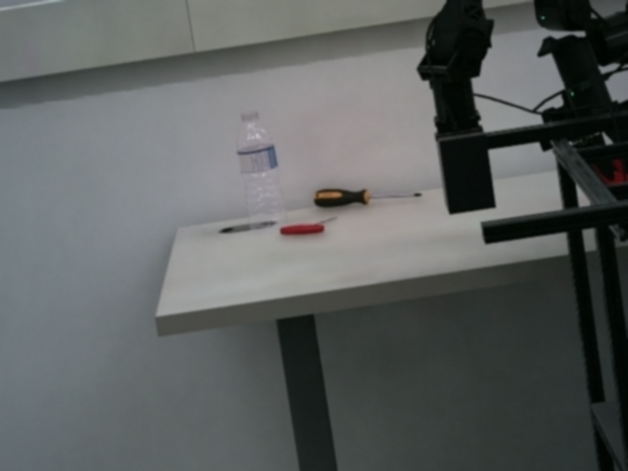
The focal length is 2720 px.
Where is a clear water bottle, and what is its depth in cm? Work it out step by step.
Location: (252, 152)
Edge pixels: (250, 121), (270, 234)
Span in pixels = √((270 − 250)² + (234 − 121)²) = 115 px
True span ≈ 18.9 cm
Distance from the camera = focal length × true span / span in pixels = 2720 × 18.9 / 115 = 447.0 cm
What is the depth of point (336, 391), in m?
4.765
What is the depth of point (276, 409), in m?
4.769
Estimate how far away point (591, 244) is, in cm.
395.4
